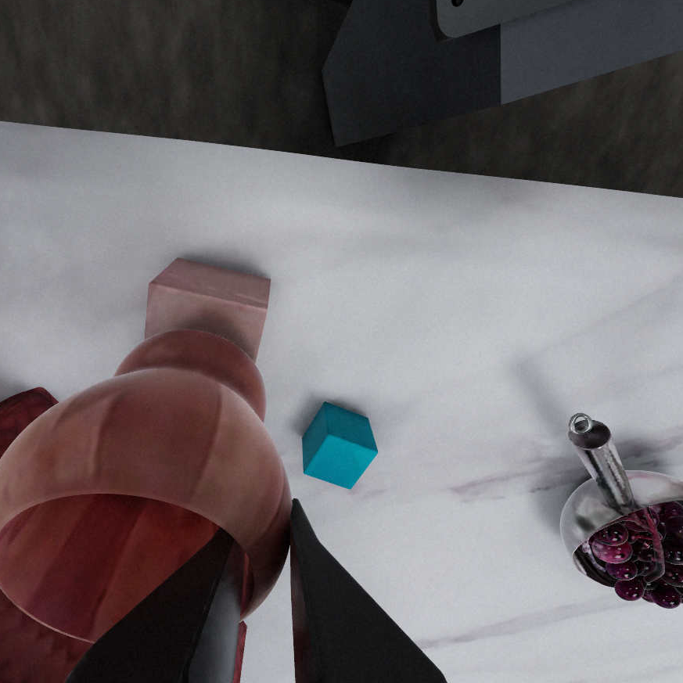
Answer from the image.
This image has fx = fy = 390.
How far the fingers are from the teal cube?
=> 0.136 meters.
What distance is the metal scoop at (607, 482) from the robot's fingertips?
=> 0.241 meters.
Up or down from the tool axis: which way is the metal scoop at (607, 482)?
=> Down.
